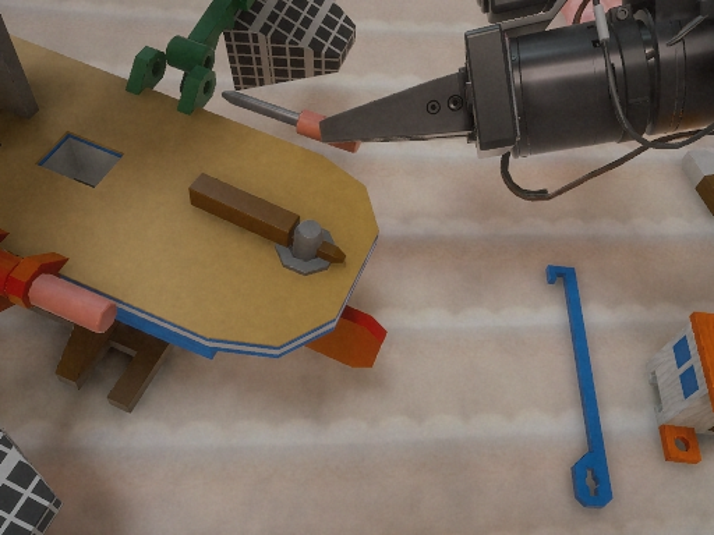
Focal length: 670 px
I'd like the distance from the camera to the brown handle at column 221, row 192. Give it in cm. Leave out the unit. 29.6
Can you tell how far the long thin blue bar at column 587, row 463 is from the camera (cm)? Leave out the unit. 39.9
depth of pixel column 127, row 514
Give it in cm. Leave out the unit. 36.0
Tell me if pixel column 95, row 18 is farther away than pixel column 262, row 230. yes
